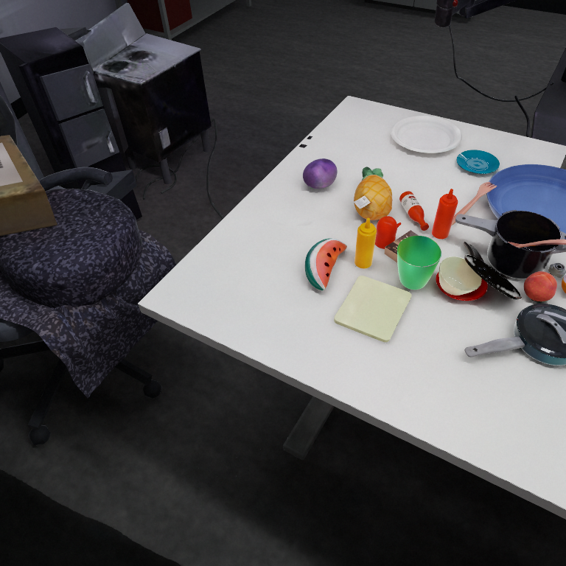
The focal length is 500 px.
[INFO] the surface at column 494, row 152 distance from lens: 123.1 centimetres.
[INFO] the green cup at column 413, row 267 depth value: 87.2 centimetres.
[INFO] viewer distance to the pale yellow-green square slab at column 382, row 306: 90.1 centimetres.
